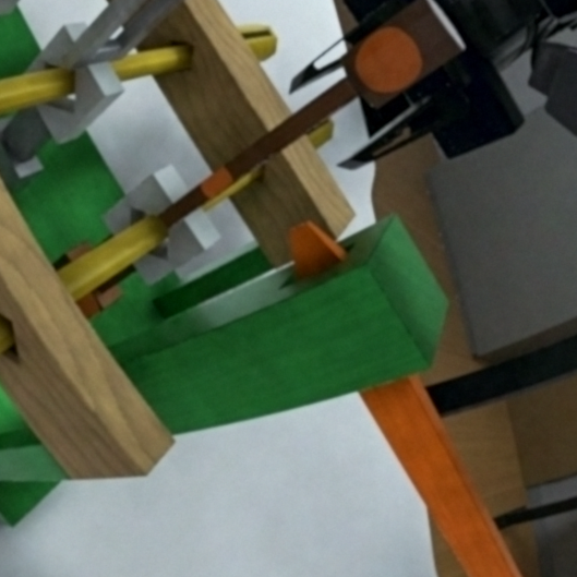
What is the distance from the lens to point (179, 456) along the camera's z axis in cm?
21.1

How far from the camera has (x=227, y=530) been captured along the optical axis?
0.214 m

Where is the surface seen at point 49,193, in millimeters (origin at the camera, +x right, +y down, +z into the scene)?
(-95, -34, 191)

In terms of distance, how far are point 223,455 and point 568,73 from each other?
0.207 meters

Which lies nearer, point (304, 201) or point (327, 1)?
point (304, 201)

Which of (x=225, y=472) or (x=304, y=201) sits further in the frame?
(x=225, y=472)

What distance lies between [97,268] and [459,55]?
7.63 inches

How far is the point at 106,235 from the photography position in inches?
8.21

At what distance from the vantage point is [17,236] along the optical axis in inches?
3.16

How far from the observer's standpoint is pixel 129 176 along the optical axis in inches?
9.47

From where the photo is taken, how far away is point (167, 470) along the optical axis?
0.667 feet

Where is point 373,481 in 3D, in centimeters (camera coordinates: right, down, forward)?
(5.1, 12.0, 30.7)

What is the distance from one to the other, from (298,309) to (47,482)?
0.112 metres

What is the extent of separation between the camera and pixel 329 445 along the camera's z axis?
28.8cm

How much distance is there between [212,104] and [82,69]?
0.182ft

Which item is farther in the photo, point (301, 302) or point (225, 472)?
point (225, 472)

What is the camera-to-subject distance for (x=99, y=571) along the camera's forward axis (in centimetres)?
16.4

